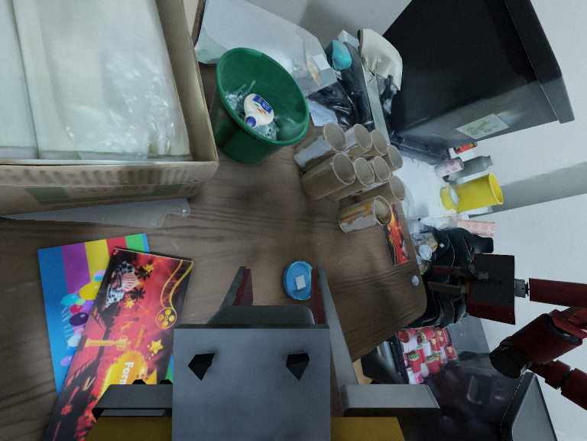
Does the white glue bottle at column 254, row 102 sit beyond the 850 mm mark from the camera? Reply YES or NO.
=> NO
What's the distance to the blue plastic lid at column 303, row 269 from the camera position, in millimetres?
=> 434 mm
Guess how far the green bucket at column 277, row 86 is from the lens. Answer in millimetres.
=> 405 mm
